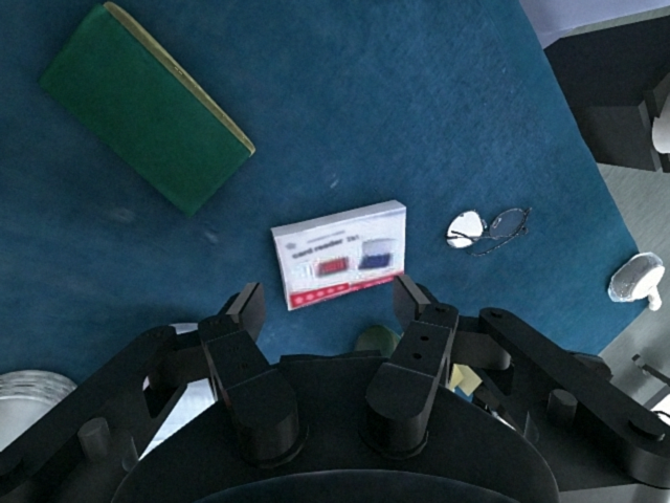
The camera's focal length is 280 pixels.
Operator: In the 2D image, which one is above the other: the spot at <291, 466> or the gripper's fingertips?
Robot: the gripper's fingertips
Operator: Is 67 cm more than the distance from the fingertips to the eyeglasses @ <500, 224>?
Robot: yep
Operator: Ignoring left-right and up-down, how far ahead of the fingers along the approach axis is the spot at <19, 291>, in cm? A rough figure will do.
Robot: about 8 cm
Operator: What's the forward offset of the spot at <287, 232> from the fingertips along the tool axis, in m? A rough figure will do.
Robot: about 0.11 m
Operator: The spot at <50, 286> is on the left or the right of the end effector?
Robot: left
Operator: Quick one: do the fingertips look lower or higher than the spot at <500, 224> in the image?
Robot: lower
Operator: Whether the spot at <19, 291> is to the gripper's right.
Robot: nope
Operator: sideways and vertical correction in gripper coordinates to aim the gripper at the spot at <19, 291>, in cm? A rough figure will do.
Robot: left: 25 cm / down: 3 cm
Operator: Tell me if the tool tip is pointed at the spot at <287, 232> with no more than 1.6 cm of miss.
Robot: nope
